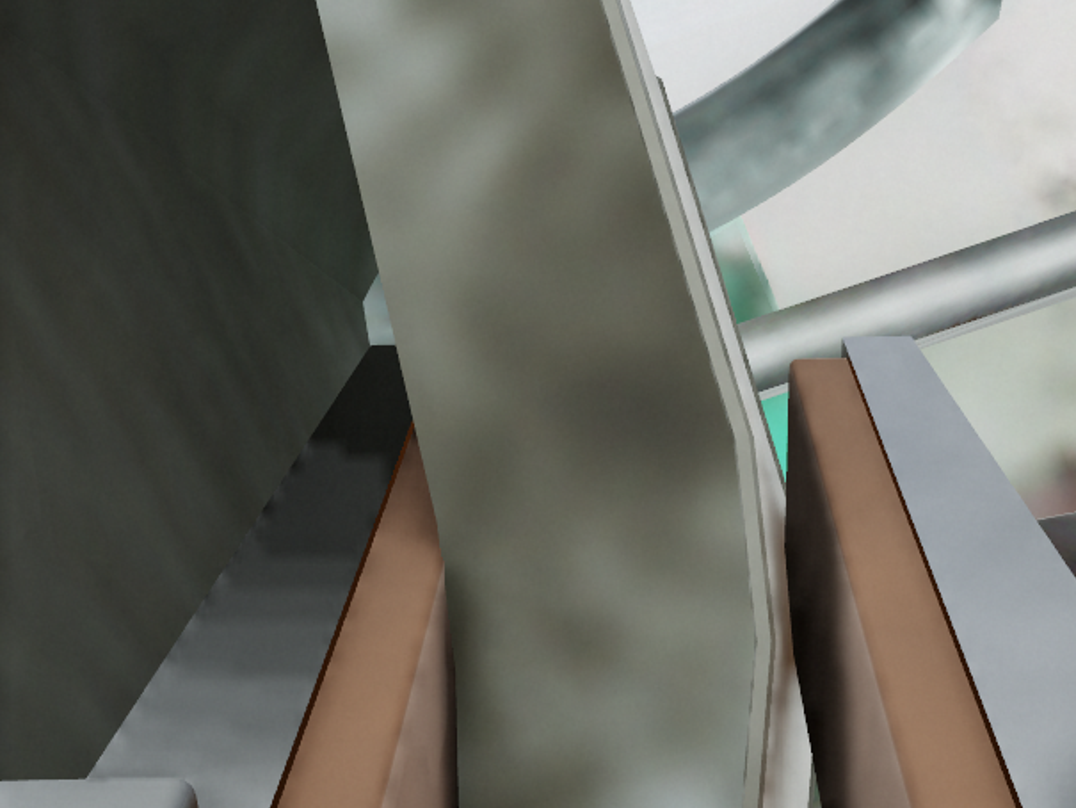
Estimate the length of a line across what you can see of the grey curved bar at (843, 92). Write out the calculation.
True span ≈ 1.4 cm
Opposite edges: (796, 30), (870, 127)
Span in pixels = sqrt((870 - 796)^2 + (127 - 30)^2) = 122 px
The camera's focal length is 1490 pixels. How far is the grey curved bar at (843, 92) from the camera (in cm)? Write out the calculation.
Distance from the camera = focal length * true span / span in pixels = 1490 * 1.4 / 122 = 17.1 cm
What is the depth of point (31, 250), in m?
0.078
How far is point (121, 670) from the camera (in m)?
0.079
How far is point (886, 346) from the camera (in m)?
0.080
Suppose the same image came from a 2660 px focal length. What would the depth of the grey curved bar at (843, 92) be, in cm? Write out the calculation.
Distance from the camera = focal length * true span / span in pixels = 2660 * 1.4 / 122 = 30.5 cm
